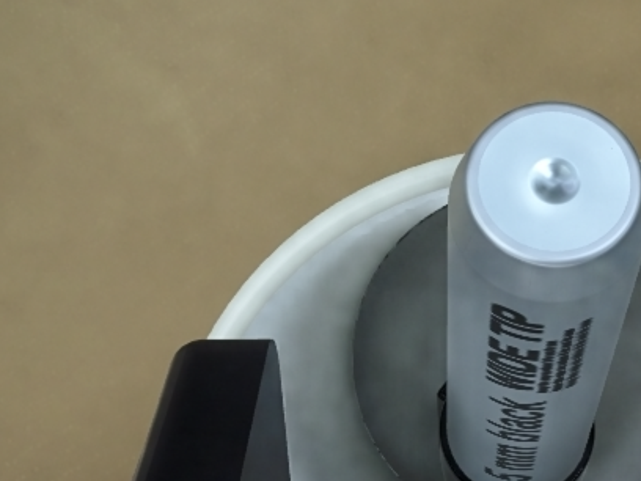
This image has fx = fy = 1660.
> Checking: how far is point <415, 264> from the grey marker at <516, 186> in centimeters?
roughly 12.7 centimeters
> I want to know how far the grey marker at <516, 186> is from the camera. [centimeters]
roughly 16.0 centimeters
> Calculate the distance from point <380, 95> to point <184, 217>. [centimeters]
roughly 4.2 centimeters
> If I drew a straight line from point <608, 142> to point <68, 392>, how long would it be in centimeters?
roughly 16.8 centimeters
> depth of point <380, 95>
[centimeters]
roughly 29.6 centimeters
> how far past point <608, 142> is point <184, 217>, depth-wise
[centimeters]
roughly 14.1 centimeters
